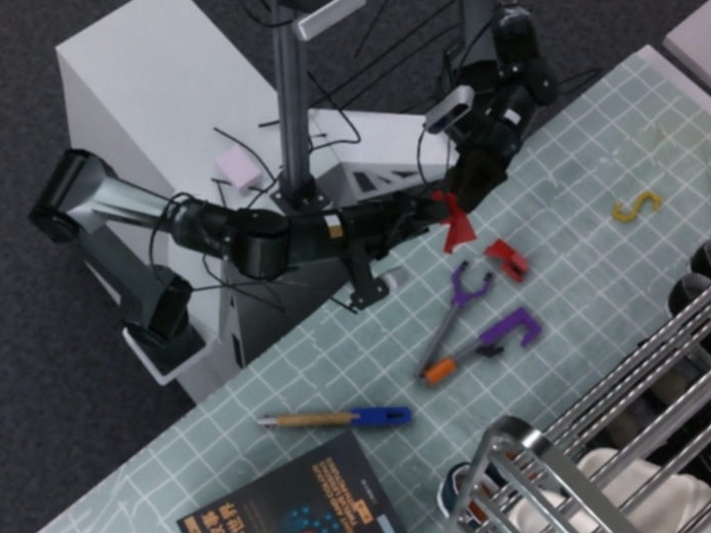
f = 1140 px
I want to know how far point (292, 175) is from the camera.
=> around 5.6 feet
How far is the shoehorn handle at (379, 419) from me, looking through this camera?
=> around 5.3 feet
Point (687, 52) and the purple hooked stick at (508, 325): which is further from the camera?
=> point (687, 52)
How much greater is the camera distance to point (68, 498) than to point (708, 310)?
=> around 3.3 feet
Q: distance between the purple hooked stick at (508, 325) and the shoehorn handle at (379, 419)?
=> around 0.8 feet
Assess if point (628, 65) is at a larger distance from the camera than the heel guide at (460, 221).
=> yes
